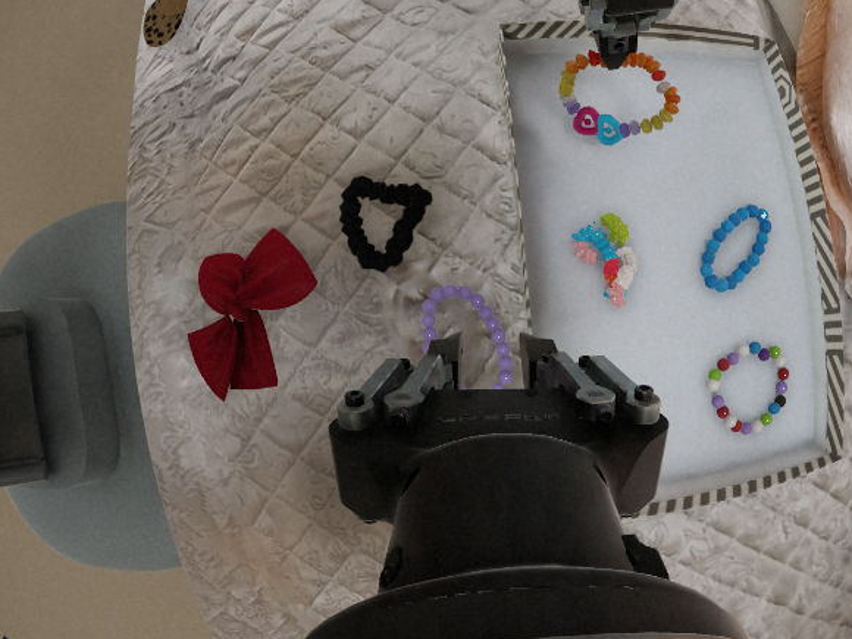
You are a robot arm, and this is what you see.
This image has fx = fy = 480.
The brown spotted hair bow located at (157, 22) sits 32.9 cm from the camera.
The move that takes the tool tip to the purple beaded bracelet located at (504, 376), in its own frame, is 1.1 cm to the right, 4.4 cm down and 5.5 cm forward.
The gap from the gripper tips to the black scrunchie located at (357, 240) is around 12.2 cm.
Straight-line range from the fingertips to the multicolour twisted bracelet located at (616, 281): 10.9 cm.
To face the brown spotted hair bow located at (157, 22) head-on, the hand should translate 30.8 cm to the left and 25.3 cm up.
